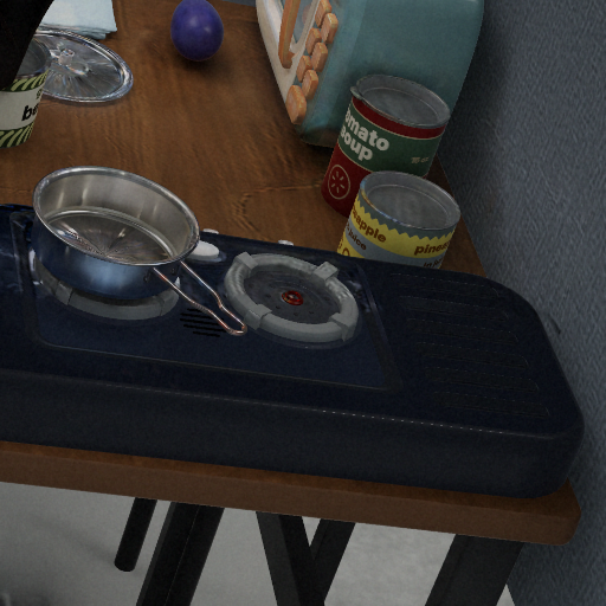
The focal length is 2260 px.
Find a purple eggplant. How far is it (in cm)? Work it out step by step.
Location: (193, 19)
Edge pixels: (170, 30), (223, 30)
Apparent size = 223 − 170 = 53 px
True size ≈ 3.9 cm
Distance = focal length × true size / apparent size = 2260 × 3.9 / 53 = 166.3 cm
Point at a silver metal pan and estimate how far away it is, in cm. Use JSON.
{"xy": [102, 225], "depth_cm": 133.7}
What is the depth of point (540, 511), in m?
1.324
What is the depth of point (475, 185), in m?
1.591
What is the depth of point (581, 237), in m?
1.416
